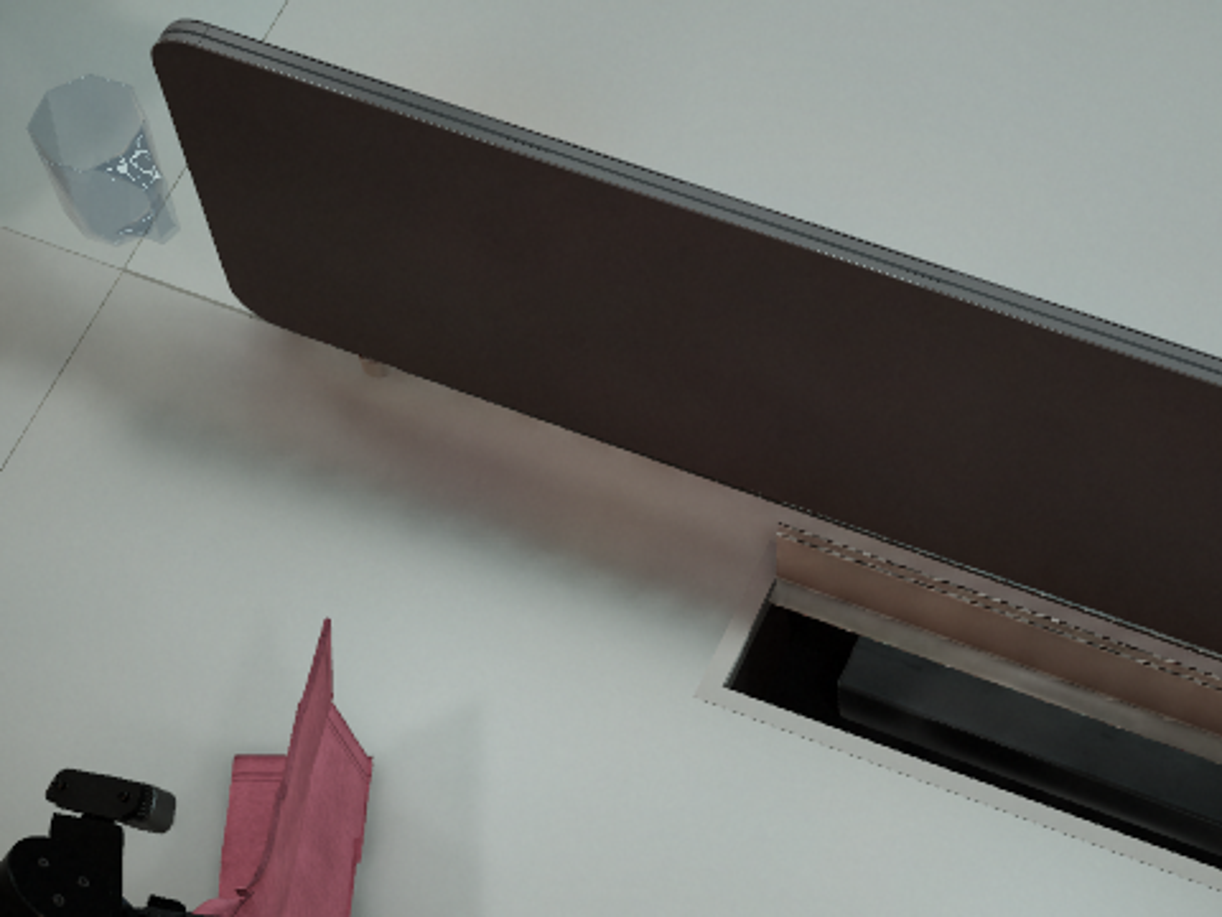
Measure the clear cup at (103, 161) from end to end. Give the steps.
Actual size ≈ 11.8 cm
Edges: (68, 81), (138, 239)
Size in pixels = √((138 − 68)² + (239 − 81)²) = 173 px
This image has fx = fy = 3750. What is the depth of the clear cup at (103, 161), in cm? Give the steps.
Distance from the camera = focal length × actual size ÷ size in pixels = 3750 × 11.8 ÷ 173 = 255.8 cm
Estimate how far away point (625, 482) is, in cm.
248.1
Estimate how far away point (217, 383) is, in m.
2.534
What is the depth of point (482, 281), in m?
2.356
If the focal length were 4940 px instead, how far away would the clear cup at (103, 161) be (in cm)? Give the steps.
Distance from the camera = focal length × actual size ÷ size in pixels = 4940 × 11.8 ÷ 173 = 336.9 cm
